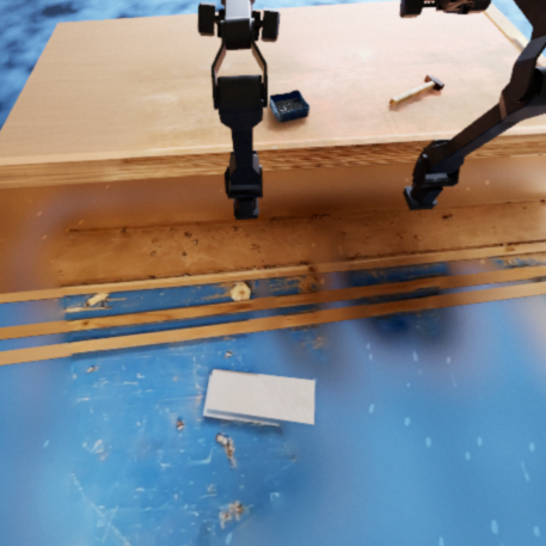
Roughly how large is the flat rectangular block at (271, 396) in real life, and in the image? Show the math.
True size: about 29.4 cm
Opposite edges: (210, 389), (313, 402)
Apparent size = sqrt((313 - 210)^2 + (402 - 389)^2) = 104 px
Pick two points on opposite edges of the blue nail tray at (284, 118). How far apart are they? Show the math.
True size: about 11.9 cm
Opposite edges: (271, 109), (306, 102)
Apparent size = sqrt((306 - 271)^2 + (109 - 102)^2) = 36 px
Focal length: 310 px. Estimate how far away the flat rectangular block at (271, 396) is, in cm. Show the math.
Depth = focal length * true size / apparent size = 310 * 29.4 / 104 = 87.6 cm
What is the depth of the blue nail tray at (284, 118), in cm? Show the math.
Depth = focal length * true size / apparent size = 310 * 11.9 / 36 = 102.5 cm
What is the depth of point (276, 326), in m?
0.97
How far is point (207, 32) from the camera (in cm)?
70.9
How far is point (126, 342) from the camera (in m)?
0.96
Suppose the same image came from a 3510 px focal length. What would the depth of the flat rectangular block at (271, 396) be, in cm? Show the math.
Depth = focal length * true size / apparent size = 3510 * 29.4 / 104 = 992.2 cm
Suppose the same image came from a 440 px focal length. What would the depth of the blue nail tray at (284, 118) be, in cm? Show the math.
Depth = focal length * true size / apparent size = 440 * 11.9 / 36 = 145.4 cm
